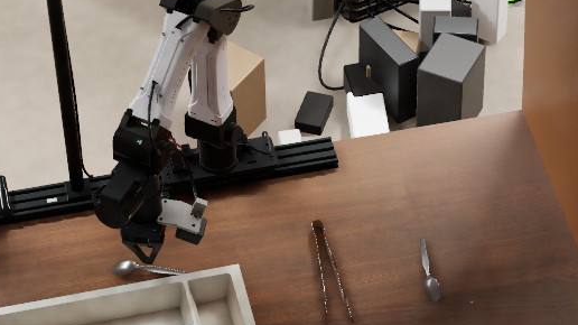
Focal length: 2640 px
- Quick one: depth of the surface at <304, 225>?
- Depth: 4.45 m.
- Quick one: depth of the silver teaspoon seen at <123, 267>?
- Depth: 4.37 m.
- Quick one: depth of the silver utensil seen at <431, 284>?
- Depth: 4.33 m.
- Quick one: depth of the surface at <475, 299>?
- Depth: 4.33 m.
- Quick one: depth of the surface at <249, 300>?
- Depth: 4.34 m.
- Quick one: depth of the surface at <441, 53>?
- Depth: 5.53 m.
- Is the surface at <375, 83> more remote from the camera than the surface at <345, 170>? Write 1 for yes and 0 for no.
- 1
